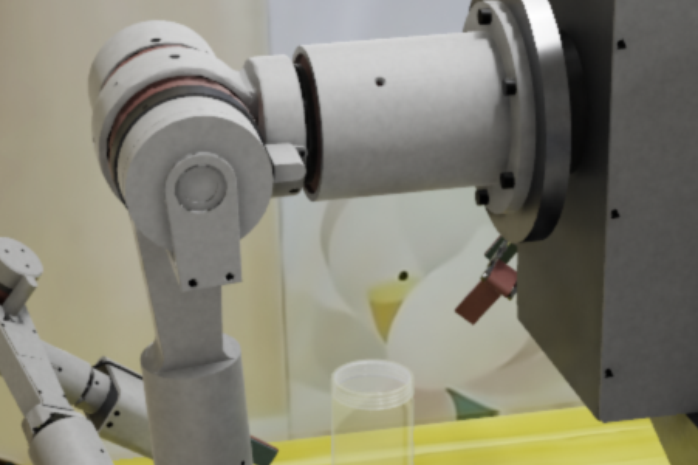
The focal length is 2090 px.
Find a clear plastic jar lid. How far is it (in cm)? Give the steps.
Position in the image: (384, 383)
Endpoints: (331, 385), (414, 385)
Size in pixels = 414 - 331 = 83 px
True size: about 7.1 cm
Depth = focal length * true size / size in pixels = 2090 * 7.1 / 83 = 178.8 cm
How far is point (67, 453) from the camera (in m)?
1.52
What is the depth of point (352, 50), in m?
1.23
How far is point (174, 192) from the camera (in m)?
1.16
